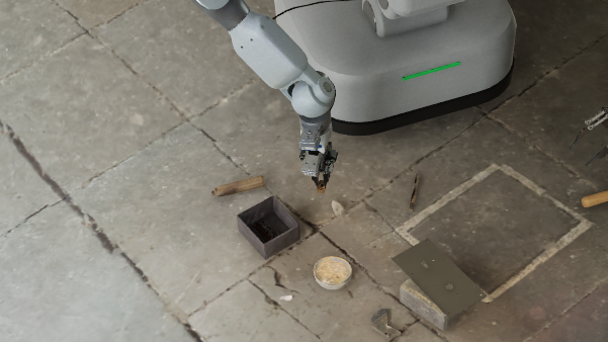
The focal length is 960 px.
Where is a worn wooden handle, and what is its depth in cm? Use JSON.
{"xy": [240, 185], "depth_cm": 257.8}
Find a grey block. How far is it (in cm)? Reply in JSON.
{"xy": [424, 303], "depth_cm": 221.9}
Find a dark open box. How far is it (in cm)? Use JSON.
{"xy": [280, 224], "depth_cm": 250.6}
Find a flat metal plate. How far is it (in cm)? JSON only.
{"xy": [424, 275], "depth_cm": 226.5}
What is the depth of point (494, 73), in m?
2.558
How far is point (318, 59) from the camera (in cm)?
252.3
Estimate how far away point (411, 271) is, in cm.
227.7
